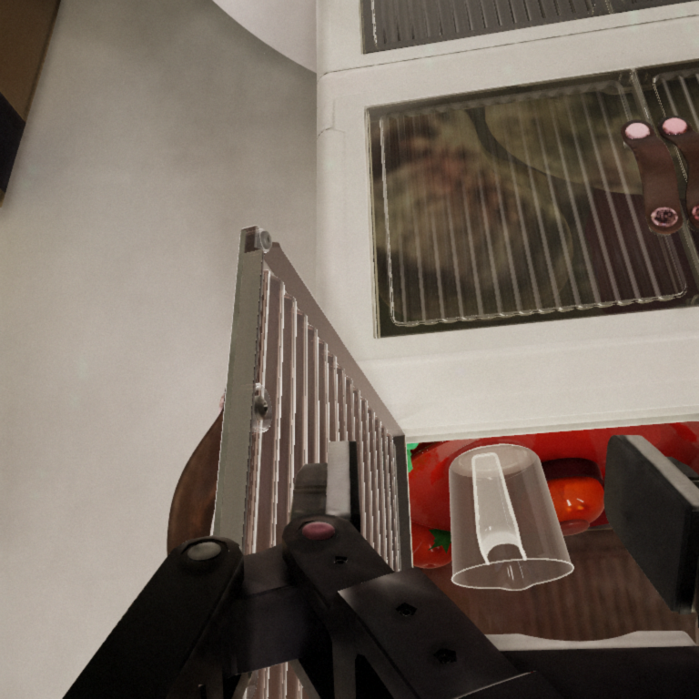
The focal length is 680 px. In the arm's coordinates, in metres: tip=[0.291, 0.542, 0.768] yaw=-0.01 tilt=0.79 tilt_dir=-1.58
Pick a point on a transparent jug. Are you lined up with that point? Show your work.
Transparent jug: pixel (517, 496)
Going straight down, the gripper lands: above the picture
Error right in the picture ≈ 0.087 m
Error up in the picture ≈ -0.284 m
Picture right, in the arm's axes = (cos(yaw), sin(yaw)) = (cos(-0.01), sin(-0.01)) = (1.000, -0.010)
Picture up, in the arm's axes = (-sin(yaw), cos(yaw)) = (0.010, 1.000)
Move = error right · picture right + error up · picture up = 0.087 · (1.000, -0.010) + (-0.284) · (0.010, 1.000) = (0.084, -0.285) m
Goal = tip + move = (0.291, 0.542) + (0.084, -0.285) = (0.375, 0.257) m
Distance to move = √(0.084² + (-0.285)²) = 0.297 m
Lined up (within 0.02 m)? 0.297 ≥ 0.02, so no
